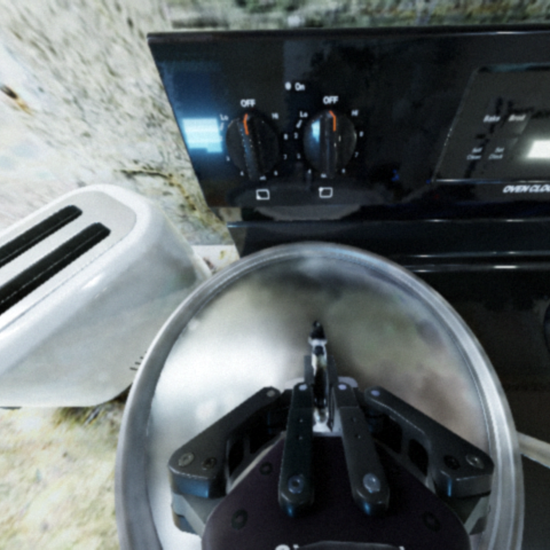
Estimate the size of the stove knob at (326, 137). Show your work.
True span ~ 5.0 cm
Endpoints: (307, 123), (351, 156)
Apparent span = sqrt((351 - 307)**2 + (156 - 123)**2) = 55 px
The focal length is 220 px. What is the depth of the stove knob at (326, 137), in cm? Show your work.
Depth = focal length * true span / apparent span = 220 * 5.0 / 55 = 20.0 cm
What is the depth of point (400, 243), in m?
0.37
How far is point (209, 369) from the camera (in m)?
0.20
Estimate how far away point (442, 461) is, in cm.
8.6
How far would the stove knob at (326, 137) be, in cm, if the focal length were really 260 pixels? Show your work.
Depth = focal length * true span / apparent span = 260 * 5.0 / 55 = 23.6 cm
